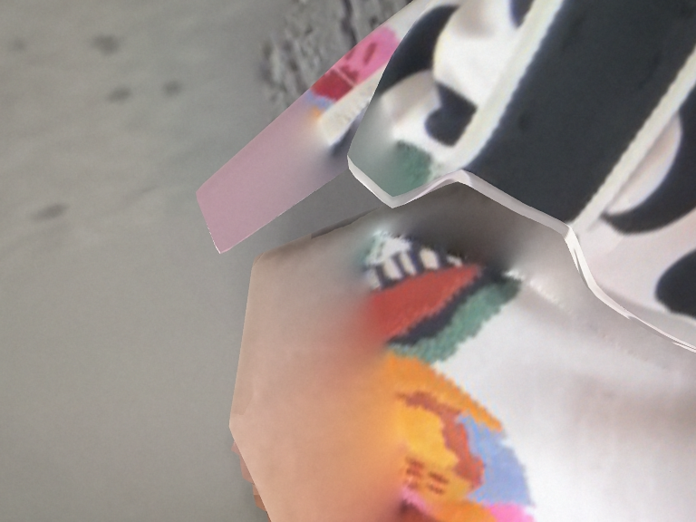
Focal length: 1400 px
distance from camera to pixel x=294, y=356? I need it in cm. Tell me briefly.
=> 41.6 cm, roughly.
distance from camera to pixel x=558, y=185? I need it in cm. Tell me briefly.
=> 31.3 cm, roughly.
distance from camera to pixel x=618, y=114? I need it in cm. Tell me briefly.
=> 30.7 cm, roughly.
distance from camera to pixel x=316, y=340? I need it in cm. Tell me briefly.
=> 41.5 cm, roughly.
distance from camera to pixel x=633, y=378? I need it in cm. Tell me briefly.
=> 41.5 cm, roughly.
